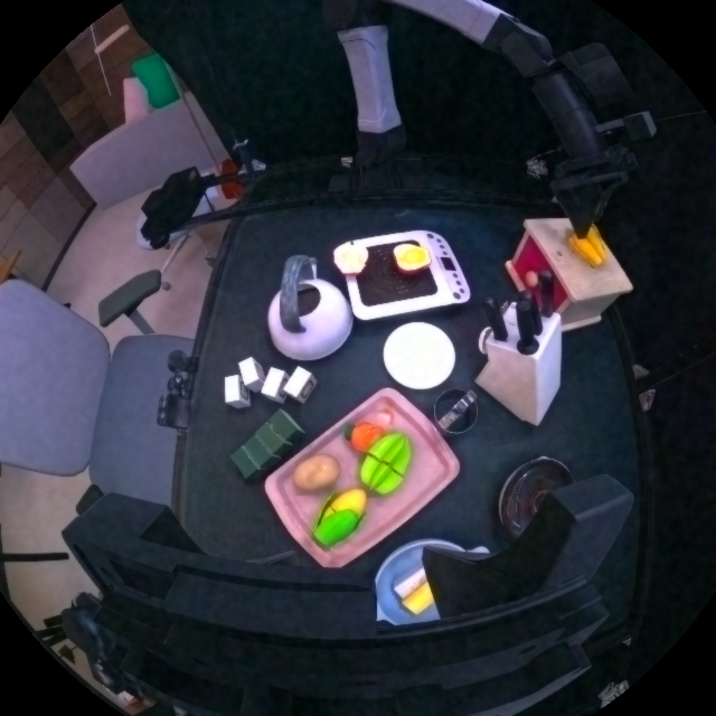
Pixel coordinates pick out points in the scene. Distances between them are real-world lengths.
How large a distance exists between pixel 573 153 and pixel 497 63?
1.236 ft

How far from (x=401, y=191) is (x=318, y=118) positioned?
28.2cm

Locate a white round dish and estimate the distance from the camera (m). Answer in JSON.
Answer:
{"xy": [422, 368], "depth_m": 0.396}

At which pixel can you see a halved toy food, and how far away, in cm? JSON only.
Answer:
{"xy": [348, 263], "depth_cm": 40.8}

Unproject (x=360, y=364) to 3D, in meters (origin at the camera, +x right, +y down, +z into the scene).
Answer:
(0.004, 0.009, 0.409)

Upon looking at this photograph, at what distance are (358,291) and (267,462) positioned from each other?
0.863ft

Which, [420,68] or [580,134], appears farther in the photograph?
[420,68]

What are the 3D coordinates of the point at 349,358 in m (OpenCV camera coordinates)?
(-0.012, 0.001, 0.414)

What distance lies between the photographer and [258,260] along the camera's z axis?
19.86 inches

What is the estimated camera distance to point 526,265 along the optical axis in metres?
0.402

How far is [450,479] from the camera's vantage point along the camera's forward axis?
329mm

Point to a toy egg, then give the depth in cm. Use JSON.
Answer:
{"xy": [312, 469], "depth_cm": 31.7}

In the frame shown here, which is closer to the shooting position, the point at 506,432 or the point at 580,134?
the point at 580,134

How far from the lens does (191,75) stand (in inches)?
14.70

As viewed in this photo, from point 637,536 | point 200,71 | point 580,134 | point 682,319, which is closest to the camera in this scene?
point 580,134

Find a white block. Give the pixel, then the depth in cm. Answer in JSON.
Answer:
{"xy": [298, 382], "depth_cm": 36.7}

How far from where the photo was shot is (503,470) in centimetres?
33.5

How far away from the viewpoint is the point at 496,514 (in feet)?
1.031

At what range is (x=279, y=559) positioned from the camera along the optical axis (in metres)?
0.100

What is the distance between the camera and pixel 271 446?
337 millimetres

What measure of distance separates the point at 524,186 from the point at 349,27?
531 mm

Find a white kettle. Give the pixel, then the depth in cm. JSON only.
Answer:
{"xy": [302, 313], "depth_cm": 44.6}
